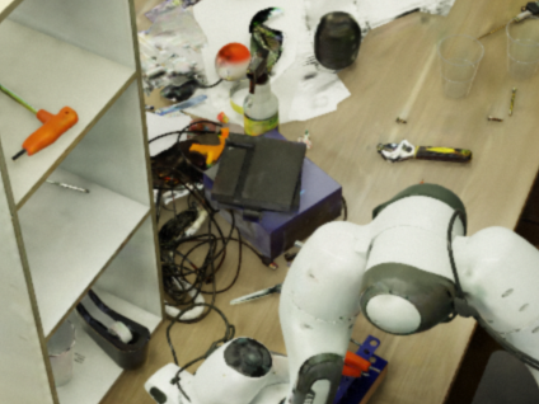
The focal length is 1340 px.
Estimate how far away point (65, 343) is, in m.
2.26
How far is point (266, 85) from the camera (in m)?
2.46
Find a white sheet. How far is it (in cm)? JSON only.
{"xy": [301, 88], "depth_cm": 270.3}
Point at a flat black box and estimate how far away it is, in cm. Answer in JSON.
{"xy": [248, 163], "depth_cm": 242.9}
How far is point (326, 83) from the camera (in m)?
2.71
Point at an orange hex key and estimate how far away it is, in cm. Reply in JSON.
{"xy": [50, 126], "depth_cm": 178.8}
